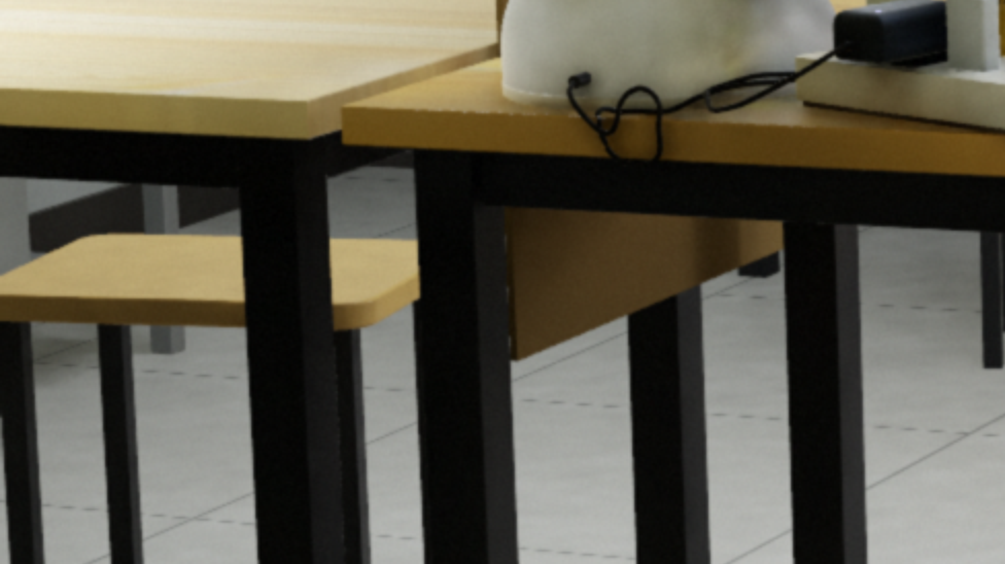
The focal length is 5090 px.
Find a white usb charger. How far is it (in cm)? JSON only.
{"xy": [979, 21], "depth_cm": 286.7}
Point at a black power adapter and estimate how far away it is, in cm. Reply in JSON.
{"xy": [874, 31], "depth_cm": 286.7}
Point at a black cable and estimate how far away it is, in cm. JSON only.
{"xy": [723, 87], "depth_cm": 295.2}
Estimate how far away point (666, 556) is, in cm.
357.3
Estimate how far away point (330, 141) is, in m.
3.120
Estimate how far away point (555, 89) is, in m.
2.972
